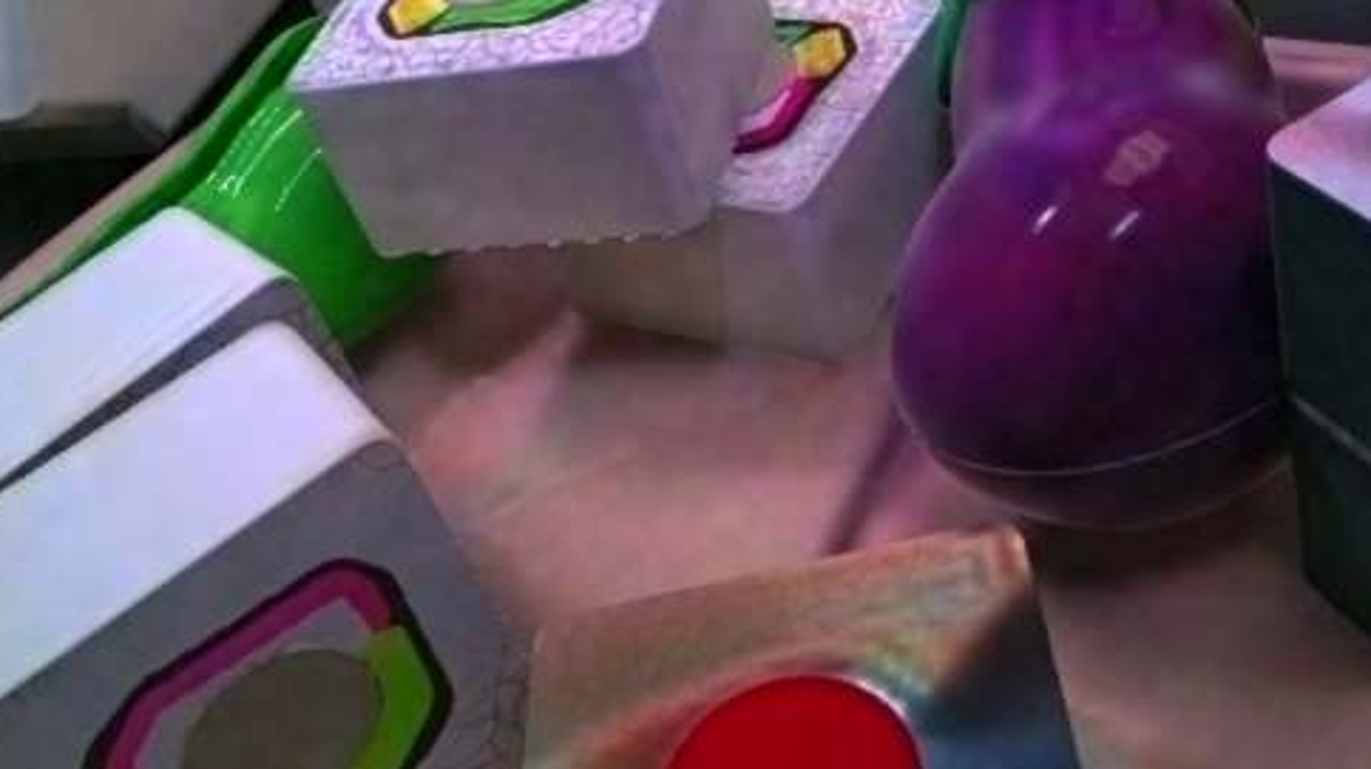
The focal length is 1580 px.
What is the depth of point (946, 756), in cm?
9.9
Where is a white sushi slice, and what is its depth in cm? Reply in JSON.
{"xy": [248, 639], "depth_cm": 11.3}
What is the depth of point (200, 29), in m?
0.239
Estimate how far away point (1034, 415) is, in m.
0.116
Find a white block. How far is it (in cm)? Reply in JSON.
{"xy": [529, 126], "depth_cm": 14.4}
